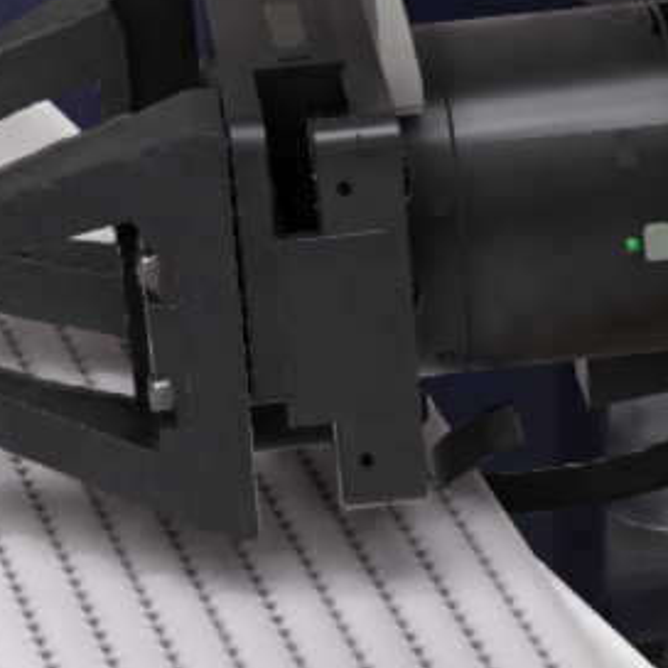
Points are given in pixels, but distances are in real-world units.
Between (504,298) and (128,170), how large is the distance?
70 mm

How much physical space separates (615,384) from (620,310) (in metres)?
0.027

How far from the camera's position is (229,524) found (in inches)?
29.73

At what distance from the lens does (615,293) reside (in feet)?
2.534

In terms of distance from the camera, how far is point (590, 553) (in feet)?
4.136

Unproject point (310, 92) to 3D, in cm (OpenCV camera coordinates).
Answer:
(-0.4, -3.8, 75.8)

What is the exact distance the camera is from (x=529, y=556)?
783 mm

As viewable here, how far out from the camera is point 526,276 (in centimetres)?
76.9

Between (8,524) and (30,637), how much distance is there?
3.5 centimetres

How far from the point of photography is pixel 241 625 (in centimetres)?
75.7

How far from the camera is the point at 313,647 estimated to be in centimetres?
75.2

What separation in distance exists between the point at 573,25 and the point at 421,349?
5.8cm

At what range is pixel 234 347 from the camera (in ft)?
2.441

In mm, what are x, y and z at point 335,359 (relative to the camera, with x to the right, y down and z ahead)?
(0, 4, 746)

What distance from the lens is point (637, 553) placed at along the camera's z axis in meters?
1.294

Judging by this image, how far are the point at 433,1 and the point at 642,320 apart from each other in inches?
19.88

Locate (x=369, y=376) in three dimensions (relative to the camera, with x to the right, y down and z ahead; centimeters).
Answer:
(0.5, 0.7, 74.8)
